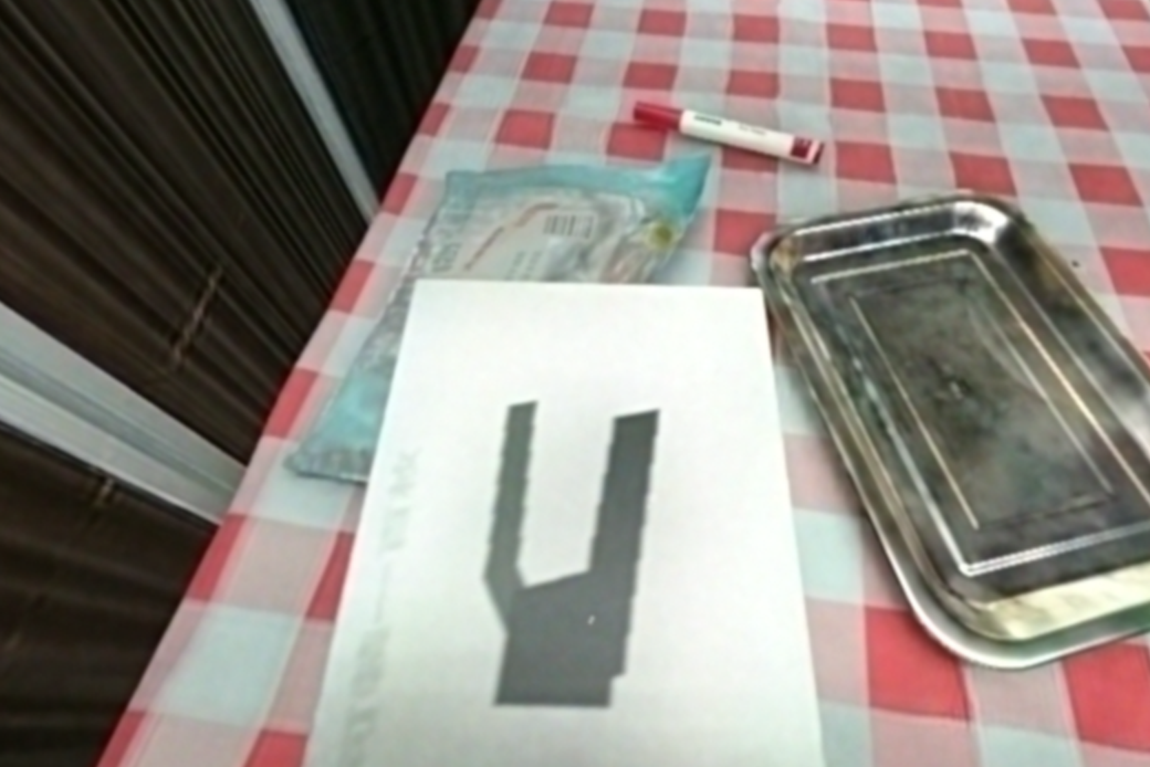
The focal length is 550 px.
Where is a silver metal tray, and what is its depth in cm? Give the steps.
Pixel: (997, 357)
Opposite edges: (921, 196), (1130, 639)
Size in the image = sqrt((1130 - 921)^2 + (639 - 196)^2) = 490 px
Real size ≈ 25.8 cm
Distance from the camera = focal length * real size / size in the image = 550 * 25.8 / 490 = 29.0 cm
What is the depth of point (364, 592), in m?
0.075
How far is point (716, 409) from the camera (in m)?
0.088
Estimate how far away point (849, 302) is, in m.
0.326
